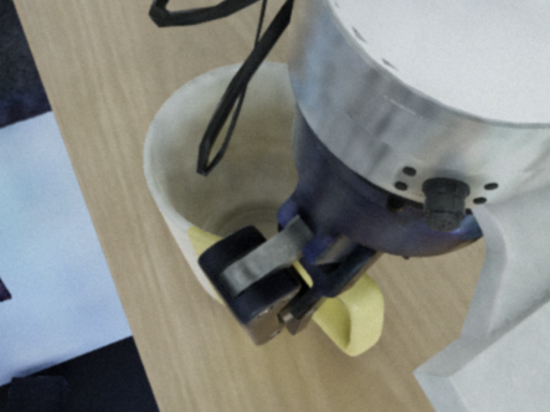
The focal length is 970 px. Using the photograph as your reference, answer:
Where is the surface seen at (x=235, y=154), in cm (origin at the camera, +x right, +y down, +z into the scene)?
(-2.0, -2.6, 49.1)

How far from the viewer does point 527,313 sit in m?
0.229

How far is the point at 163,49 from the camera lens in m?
0.593

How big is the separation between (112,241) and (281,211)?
22.6 cm

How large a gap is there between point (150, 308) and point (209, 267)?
0.195m

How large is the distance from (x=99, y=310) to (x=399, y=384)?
774 mm

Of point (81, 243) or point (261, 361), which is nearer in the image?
point (261, 361)

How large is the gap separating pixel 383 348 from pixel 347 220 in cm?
21.3

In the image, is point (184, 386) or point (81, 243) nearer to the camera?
point (184, 386)

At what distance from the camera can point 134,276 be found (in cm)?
51.0

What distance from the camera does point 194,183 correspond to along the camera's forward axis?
48.1cm

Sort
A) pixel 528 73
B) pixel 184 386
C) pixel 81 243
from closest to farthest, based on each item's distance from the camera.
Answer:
pixel 528 73, pixel 184 386, pixel 81 243

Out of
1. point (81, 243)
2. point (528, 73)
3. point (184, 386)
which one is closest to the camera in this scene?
point (528, 73)

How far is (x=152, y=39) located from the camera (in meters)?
0.598

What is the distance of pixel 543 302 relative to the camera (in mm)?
230

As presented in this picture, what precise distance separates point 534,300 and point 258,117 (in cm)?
26.1

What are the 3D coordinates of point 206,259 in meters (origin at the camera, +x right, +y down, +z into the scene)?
(-0.022, 0.018, 0.313)

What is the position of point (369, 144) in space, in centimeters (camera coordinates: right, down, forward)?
(2.2, -1.4, 22.7)

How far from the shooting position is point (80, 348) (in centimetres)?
125.3

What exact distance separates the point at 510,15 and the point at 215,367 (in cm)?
33.7

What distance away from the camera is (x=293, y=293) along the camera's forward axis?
0.318m

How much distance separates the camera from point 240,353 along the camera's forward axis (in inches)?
19.11

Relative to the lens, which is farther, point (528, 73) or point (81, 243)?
point (81, 243)
